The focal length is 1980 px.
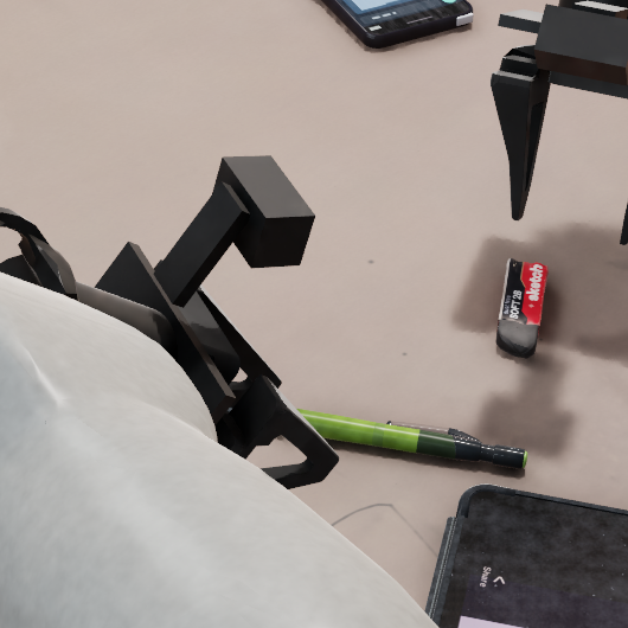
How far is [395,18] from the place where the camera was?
3.986 ft

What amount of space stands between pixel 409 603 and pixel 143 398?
129mm

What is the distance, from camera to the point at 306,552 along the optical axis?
523 millimetres

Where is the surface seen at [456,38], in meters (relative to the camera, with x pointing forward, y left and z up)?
(1.218, -0.087, 0.168)

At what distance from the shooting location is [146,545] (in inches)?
20.79

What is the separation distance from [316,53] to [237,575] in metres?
0.72

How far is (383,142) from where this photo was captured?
113.2 cm

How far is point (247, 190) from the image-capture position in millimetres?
776

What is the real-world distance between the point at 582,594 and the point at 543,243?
0.860ft

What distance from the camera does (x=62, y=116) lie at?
1140 millimetres

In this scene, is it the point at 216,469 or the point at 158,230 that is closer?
the point at 216,469

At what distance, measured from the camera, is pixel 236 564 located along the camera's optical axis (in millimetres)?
515

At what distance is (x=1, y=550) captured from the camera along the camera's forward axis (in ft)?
1.85

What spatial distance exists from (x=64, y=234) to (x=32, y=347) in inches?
18.26

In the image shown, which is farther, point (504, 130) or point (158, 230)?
point (158, 230)

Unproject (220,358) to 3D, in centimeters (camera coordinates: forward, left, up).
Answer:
(80.3, 3.8, -1.8)

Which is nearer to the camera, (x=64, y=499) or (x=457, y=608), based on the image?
(x=64, y=499)
